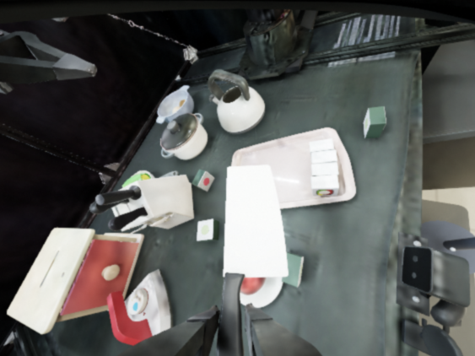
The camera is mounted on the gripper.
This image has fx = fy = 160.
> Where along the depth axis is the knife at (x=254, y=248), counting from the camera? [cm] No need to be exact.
13
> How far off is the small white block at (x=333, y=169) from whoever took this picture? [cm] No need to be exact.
24
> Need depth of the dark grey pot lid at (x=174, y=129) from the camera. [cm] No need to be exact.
39
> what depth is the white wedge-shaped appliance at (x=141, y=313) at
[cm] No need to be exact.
28
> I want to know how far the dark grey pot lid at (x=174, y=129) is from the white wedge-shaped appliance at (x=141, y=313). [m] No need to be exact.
0.37
